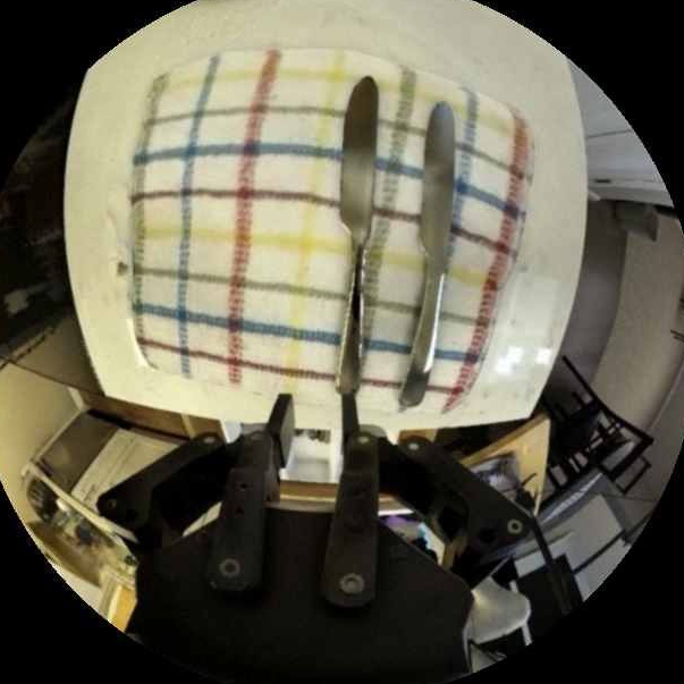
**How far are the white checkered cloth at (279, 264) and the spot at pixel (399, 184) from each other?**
Around 87 millimeters.

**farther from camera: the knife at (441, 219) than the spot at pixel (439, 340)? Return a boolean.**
false

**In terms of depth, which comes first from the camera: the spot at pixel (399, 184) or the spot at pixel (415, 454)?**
The spot at pixel (415, 454), it seems.

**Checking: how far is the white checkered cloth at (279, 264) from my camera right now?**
Depth: 144 millimeters.

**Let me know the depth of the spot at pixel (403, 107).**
Depth: 100 millimeters.

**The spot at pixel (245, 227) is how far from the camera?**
132 millimeters.

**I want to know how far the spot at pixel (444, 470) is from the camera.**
It's roughly 72 millimeters from the lens.

